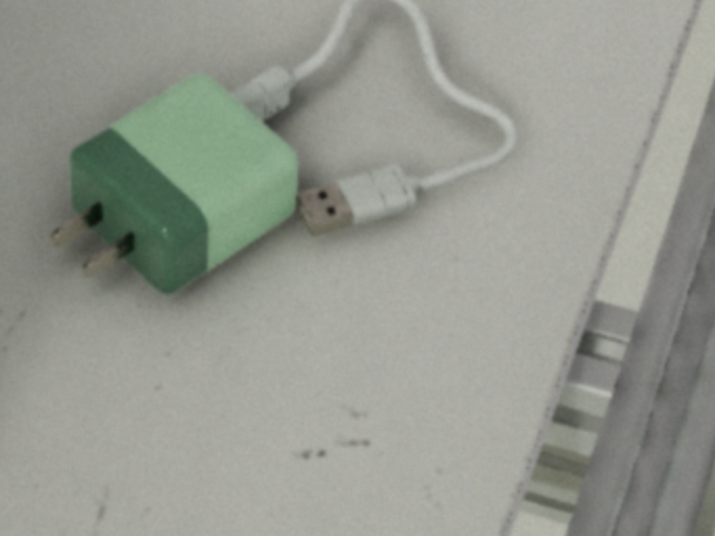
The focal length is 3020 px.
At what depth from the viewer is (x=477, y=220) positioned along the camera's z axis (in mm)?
791

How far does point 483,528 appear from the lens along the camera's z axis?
2.400 ft

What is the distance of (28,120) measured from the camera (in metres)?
0.804

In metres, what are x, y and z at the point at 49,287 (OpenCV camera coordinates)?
(-0.079, 0.005, 0.769)

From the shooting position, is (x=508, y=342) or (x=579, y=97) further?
(x=579, y=97)

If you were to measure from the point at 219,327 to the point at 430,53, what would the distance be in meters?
0.100

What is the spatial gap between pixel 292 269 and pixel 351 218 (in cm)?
2.1

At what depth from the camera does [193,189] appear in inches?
29.80

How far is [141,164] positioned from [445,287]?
0.085 meters

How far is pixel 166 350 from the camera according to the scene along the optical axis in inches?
29.89

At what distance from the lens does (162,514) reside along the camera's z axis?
0.729 metres

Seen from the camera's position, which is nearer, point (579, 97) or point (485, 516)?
point (485, 516)

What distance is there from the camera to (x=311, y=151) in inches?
31.60

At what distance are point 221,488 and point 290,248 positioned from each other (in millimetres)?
77

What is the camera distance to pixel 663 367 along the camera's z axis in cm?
78.9

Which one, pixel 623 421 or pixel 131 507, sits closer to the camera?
pixel 131 507

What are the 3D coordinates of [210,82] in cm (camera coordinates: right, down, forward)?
(-3.8, -4.8, 78.0)
